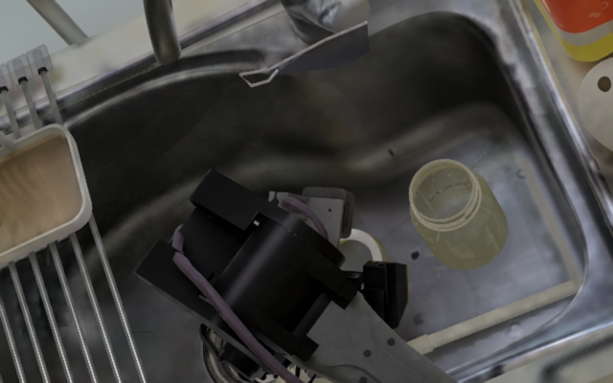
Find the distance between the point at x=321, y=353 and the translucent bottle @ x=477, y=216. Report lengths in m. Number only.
0.45
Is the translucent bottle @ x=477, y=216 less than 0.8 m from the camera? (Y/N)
N
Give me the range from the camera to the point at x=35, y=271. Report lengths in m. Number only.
1.74
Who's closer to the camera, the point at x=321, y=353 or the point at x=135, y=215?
point at x=321, y=353
